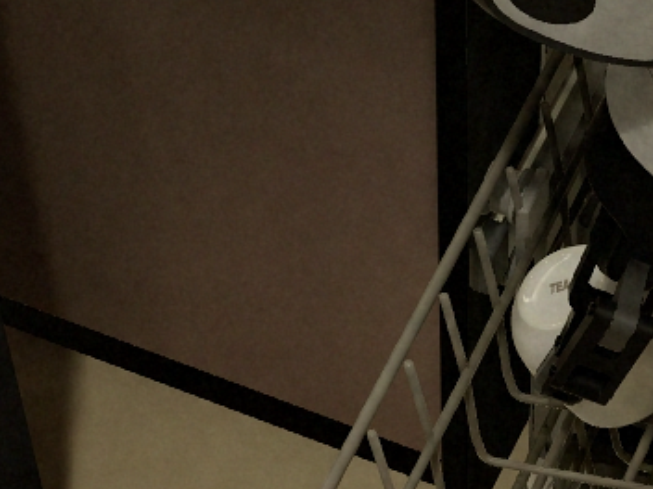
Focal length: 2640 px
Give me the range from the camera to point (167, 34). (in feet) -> approx. 4.8 ft
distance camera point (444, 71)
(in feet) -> approx. 4.5 ft
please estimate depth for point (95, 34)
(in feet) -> approx. 4.9 ft
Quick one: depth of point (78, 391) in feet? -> approx. 5.9 ft
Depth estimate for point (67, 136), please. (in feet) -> approx. 5.2 ft
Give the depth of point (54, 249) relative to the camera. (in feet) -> approx. 5.5 ft
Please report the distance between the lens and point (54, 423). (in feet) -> approx. 5.9 ft
